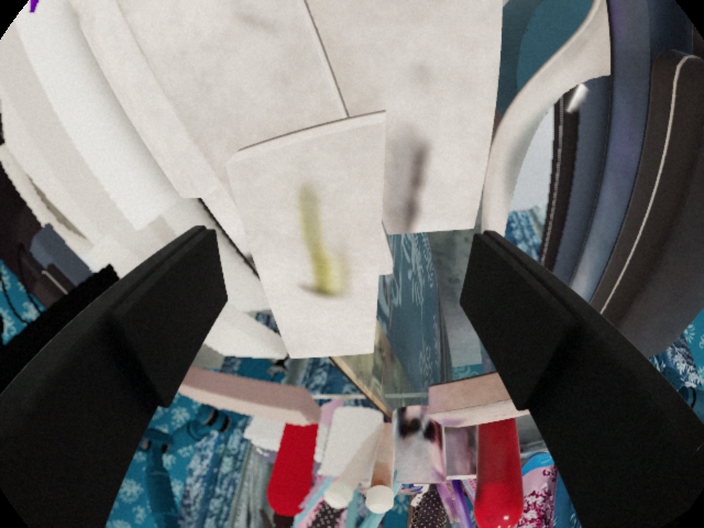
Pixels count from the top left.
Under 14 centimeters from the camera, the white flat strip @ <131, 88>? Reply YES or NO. YES
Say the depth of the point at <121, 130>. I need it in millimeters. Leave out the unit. 71
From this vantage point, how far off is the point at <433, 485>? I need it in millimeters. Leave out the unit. 254
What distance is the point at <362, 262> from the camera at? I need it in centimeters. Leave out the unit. 9.1
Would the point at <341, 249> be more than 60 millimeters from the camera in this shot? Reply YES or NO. YES
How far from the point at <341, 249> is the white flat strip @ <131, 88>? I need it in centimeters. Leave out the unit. 8.4
